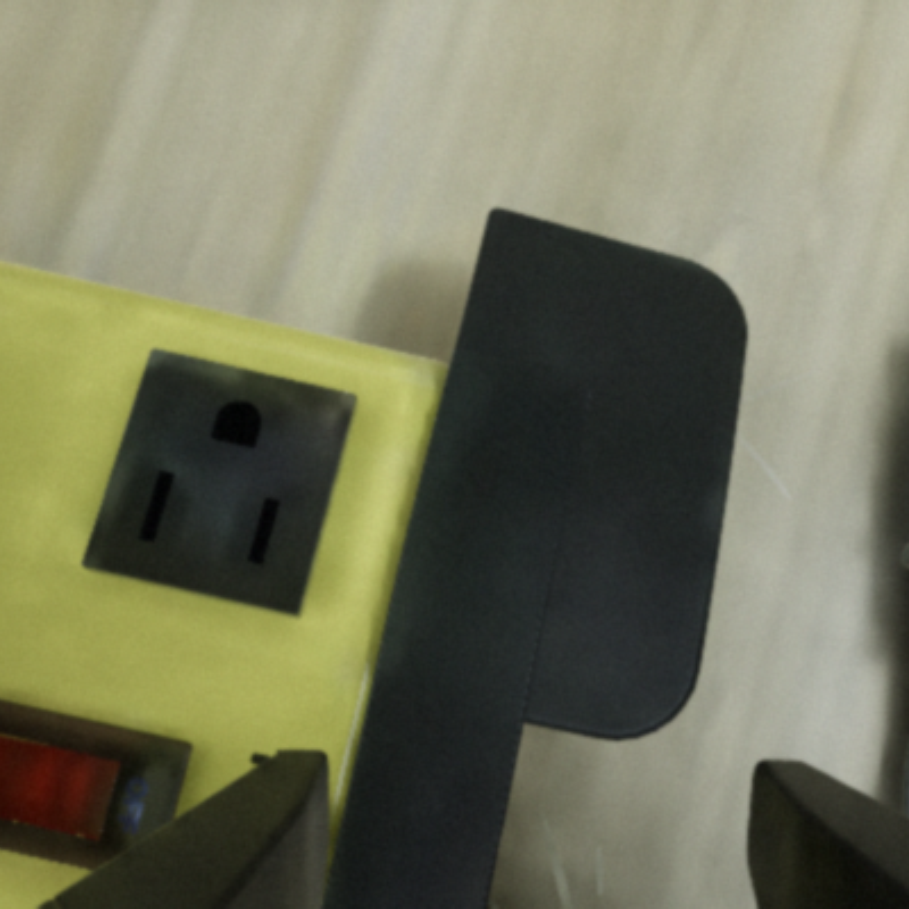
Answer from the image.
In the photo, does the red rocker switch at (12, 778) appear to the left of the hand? Yep
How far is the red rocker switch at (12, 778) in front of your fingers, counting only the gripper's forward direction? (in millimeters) 19 millimeters
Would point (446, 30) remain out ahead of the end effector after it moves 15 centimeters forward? Nope
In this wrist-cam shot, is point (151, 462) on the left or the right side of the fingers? Left
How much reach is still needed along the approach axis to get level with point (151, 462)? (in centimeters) 4 centimeters
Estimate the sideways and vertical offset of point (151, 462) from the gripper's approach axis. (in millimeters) Left: 43 millimeters, then up: 25 millimeters
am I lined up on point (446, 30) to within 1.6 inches Nope
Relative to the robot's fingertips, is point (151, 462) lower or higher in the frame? Higher
